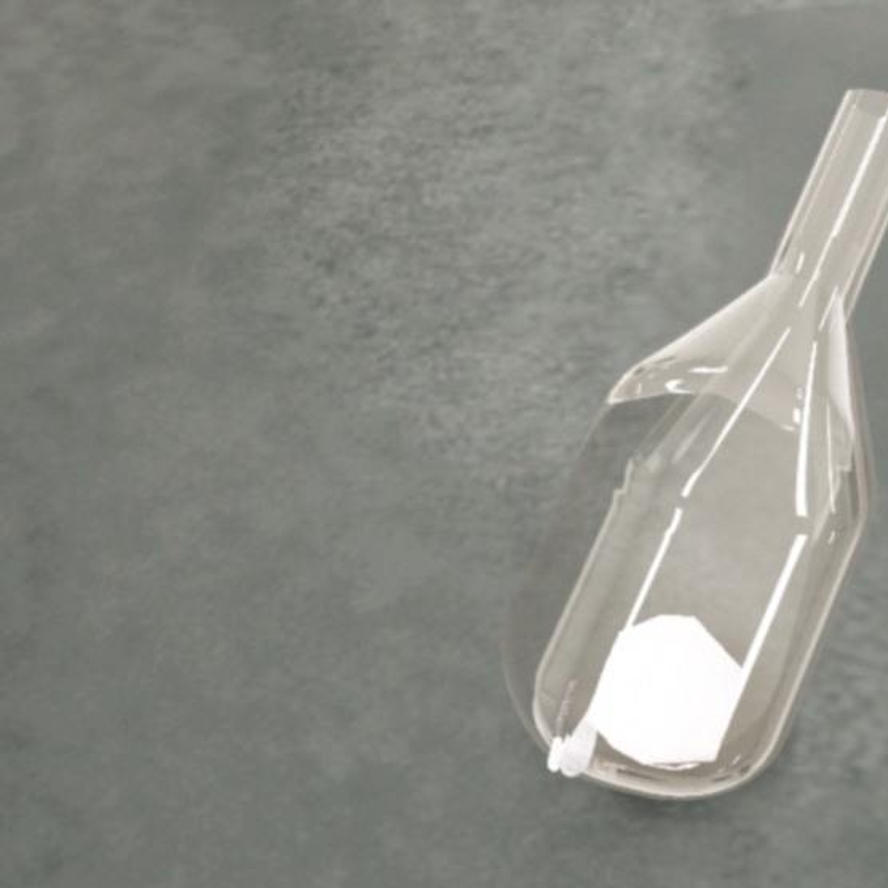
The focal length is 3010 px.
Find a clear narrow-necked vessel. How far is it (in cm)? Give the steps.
Pixel: (647, 575)
Edge pixels: (610, 386), (876, 493)
Apparent size = √((876 − 610)² + (493 − 386)²) = 287 px
Actual size ≈ 3.5 cm
Distance from the camera = focal length × actual size ÷ apparent size = 3010 × 3.5 ÷ 287 = 36.7 cm
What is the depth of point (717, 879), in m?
0.360
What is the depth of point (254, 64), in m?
0.453
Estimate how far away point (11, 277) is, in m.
0.437
